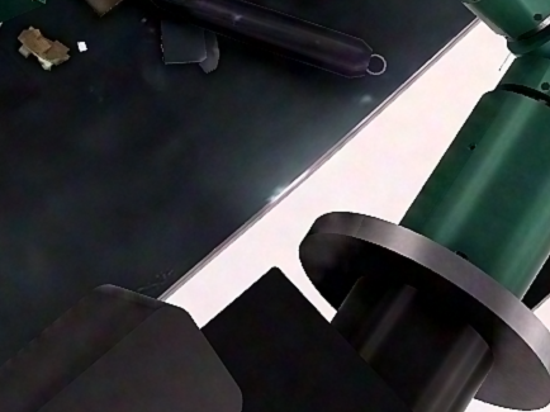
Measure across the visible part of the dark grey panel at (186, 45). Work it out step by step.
Actual size ≈ 4.5 cm
Edges: (162, 45), (217, 45)
Size in pixels = 217 − 162 = 55 px
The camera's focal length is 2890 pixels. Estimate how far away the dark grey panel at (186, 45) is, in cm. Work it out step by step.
Distance from the camera = focal length × actual size / size in pixels = 2890 × 4.5 / 55 = 236.5 cm
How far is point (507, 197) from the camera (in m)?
1.612
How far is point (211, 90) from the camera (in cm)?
231.3
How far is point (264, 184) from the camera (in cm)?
229.2
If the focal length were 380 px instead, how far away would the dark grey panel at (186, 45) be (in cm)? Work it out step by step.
Distance from the camera = focal length × actual size / size in pixels = 380 × 4.5 / 55 = 31.1 cm
